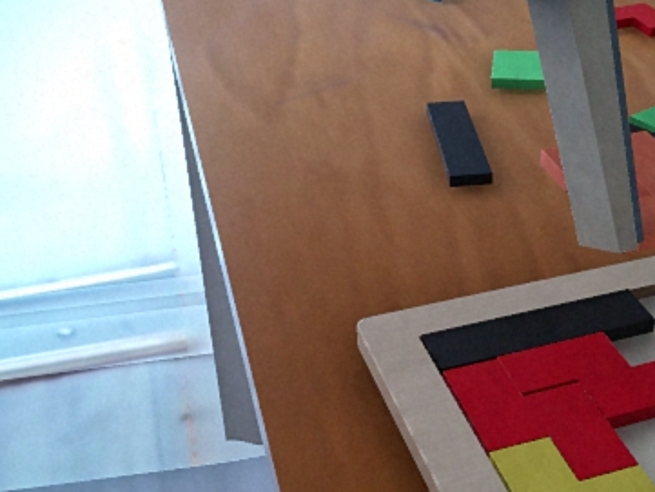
(1) Depth order question: does the point at (454,354) come after the point at (537,151) going away from the camera? Answer yes or no.
Solution: no
(2) Could you estimate how far the point at (391,196) is from the camera?
Solution: roughly 14.5 in
(3) How much larger is the depth of the point at (528,198) than that of the point at (472,467)?
Solution: roughly 4.8 in
(4) Checking: how far is the red zigzag block at (579,436) from my camera right now?
Solution: roughly 9.7 in
(5) Tell me which of the point at (336,124) and the point at (311,4) is more distant from the lens.
Solution: the point at (311,4)
